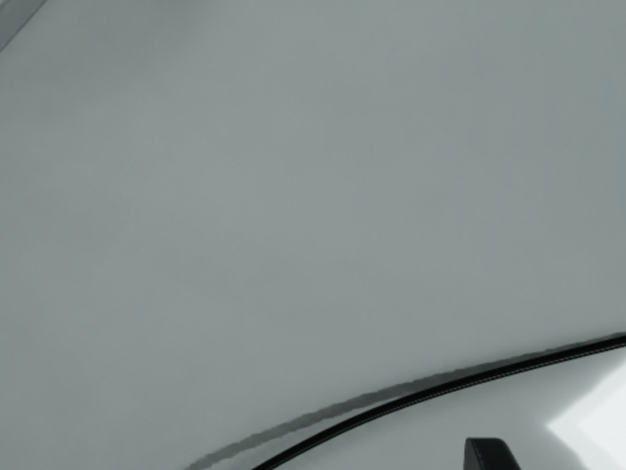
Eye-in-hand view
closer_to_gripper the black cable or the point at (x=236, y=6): point at (x=236, y=6)
